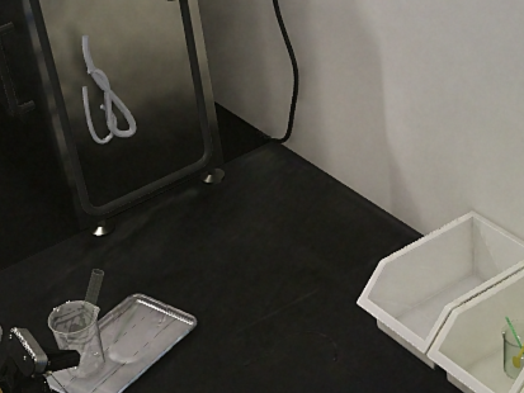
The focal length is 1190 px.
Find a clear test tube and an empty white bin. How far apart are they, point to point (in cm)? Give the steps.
Clear test tube: pixel (91, 299), depth ≈ 182.8 cm
Empty white bin: pixel (465, 257), depth ≈ 191.1 cm
Gap in the image plane ≈ 59.7 cm
Depth gap = 191.1 - 182.8 = 8.3 cm
Total distance = √(gap in the image plane² + depth gap²) = √(59.7² + 8.3²) = 60.3 cm
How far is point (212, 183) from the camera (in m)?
2.265
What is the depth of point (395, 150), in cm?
200.5
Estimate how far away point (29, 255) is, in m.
2.168
